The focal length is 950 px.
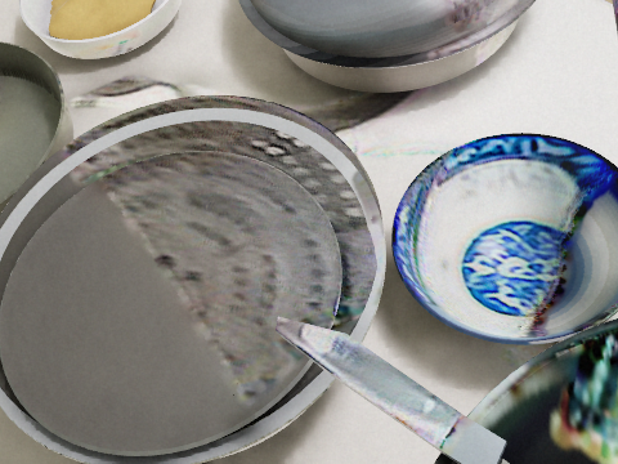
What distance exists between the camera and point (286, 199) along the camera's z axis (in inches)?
23.82

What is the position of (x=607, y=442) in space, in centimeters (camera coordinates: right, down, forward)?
(14.6, 10.3, 46.6)

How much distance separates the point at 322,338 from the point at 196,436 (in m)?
0.115

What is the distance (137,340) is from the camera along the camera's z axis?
56.1 cm

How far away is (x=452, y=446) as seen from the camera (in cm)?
41.7

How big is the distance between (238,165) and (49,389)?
0.610ft

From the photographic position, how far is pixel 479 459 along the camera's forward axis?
1.352ft

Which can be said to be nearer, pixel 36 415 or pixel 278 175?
pixel 36 415

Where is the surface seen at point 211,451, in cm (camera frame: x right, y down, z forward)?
(-5.3, 12.0, 52.2)

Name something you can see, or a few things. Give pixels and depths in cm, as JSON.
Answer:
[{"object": "plate", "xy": [125, 302], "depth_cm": 57.8}]

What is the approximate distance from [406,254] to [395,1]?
7.53 inches

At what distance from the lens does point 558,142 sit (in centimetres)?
62.4

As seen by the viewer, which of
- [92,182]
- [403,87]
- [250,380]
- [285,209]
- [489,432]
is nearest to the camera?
[489,432]

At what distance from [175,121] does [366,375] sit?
0.299 m

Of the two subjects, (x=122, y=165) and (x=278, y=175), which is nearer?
(x=278, y=175)

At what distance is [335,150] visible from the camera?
0.630m

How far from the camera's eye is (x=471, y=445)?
0.416m

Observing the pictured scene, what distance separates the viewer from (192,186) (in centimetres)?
62.4
